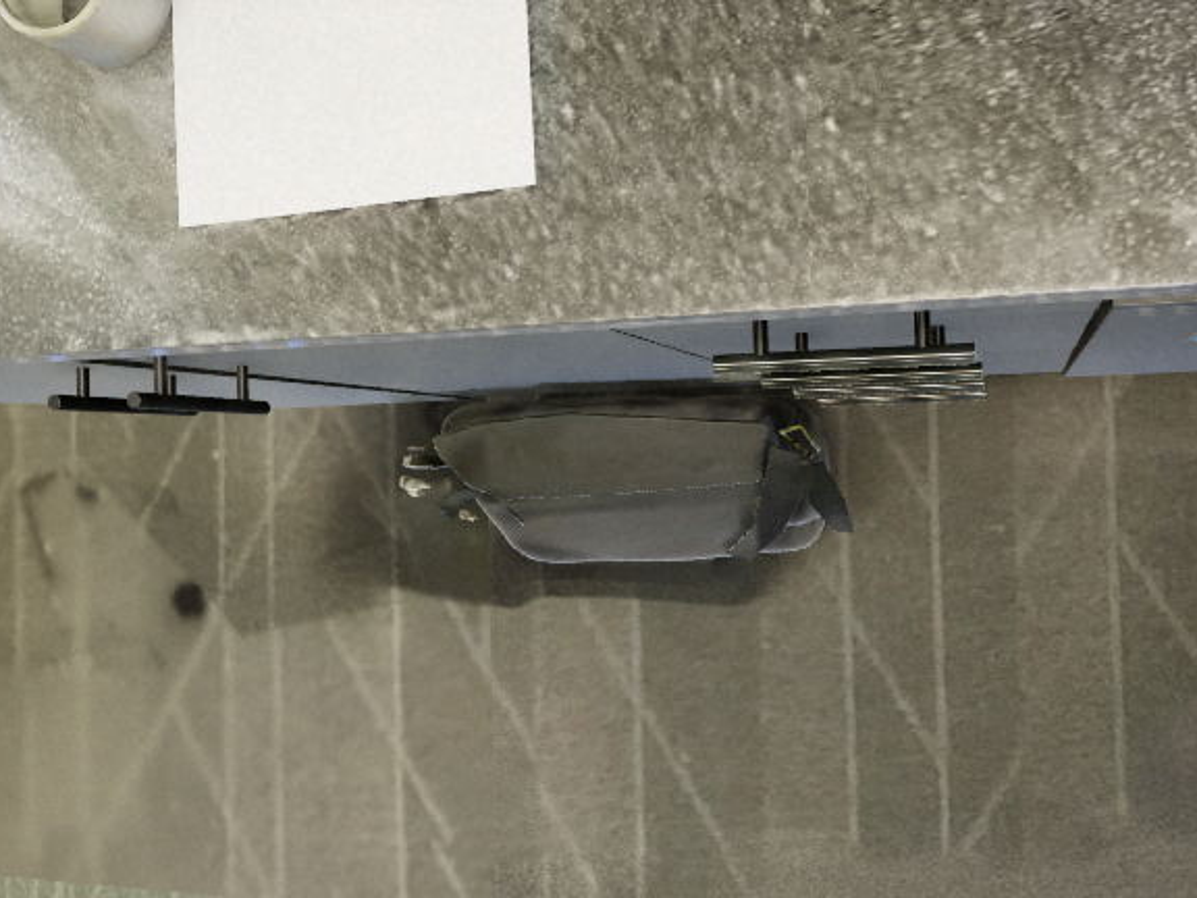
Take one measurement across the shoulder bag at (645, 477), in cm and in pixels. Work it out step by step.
Real size ≈ 41.8 cm
Edge pixels: (463, 481), (831, 474)
Apparent size = √((831 - 463)² + (481 - 474)²) = 368 px
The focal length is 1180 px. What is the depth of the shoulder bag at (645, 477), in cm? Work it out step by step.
Depth = focal length × real size / apparent size = 1180 × 41.8 / 368 = 134.0 cm
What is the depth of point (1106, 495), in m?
1.359
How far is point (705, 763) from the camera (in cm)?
148.5
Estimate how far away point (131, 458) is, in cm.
173.7
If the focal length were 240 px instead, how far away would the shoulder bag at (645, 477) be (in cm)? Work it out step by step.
Depth = focal length × real size / apparent size = 240 × 41.8 / 368 = 27.3 cm
